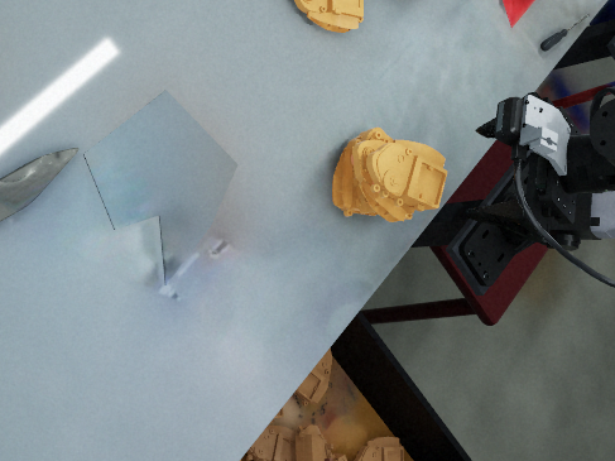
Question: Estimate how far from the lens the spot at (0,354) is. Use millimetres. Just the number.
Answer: 921

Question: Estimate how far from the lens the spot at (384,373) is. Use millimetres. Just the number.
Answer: 1630

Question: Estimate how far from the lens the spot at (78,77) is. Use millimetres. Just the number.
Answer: 983

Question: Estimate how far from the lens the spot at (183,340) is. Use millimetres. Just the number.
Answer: 1035

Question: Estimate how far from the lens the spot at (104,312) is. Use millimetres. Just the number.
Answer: 984

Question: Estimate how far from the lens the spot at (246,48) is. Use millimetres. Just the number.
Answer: 1104

